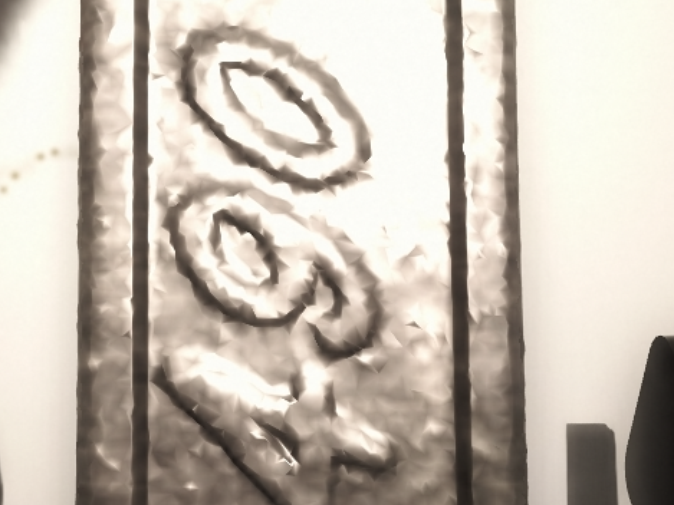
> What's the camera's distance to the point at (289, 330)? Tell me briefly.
Close to 115 mm.
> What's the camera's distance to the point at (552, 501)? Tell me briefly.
Close to 140 mm.
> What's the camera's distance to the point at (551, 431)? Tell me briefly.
Close to 142 mm.
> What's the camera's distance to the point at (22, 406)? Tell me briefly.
Close to 140 mm.
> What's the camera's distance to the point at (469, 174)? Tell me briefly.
Close to 116 mm.
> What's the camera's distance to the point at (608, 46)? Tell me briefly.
Close to 149 mm.
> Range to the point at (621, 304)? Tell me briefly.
Close to 144 mm.
